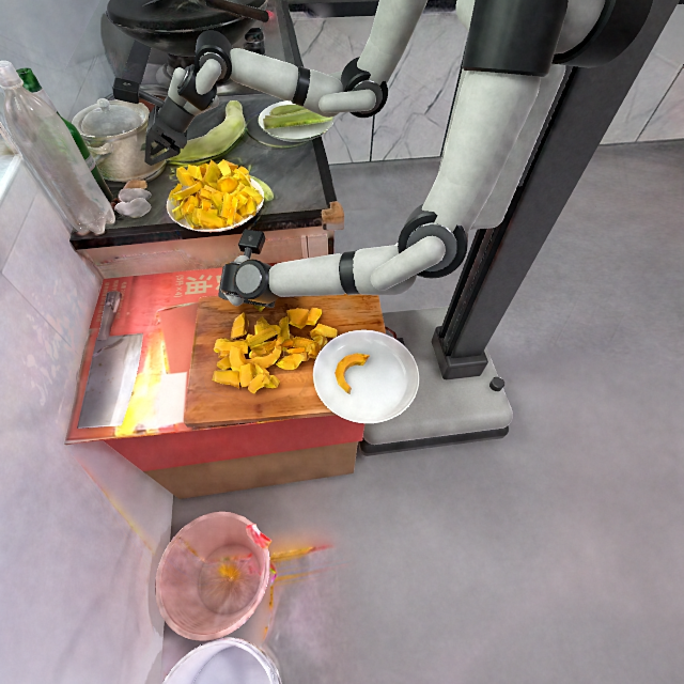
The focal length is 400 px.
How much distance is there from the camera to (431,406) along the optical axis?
48.39 inches

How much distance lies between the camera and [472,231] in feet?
6.473

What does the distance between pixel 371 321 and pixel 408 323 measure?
569mm

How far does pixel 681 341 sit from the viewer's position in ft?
5.300

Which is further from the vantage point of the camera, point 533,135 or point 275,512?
point 275,512

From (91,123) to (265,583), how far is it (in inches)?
42.92

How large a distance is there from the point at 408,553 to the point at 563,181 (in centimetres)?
102.9

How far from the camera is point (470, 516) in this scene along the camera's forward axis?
4.034ft

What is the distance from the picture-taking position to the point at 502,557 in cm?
116.8

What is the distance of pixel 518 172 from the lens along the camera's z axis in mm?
671

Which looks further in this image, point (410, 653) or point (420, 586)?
point (420, 586)

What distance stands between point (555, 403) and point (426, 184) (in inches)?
52.72

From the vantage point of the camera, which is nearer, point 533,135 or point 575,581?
point 533,135

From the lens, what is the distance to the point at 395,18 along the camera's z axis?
674mm

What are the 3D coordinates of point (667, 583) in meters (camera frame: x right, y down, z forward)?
(0.920, 0.681, 1.138)

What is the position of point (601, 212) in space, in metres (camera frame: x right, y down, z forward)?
(1.334, -0.669, 2.072)

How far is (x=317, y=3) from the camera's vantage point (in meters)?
1.664
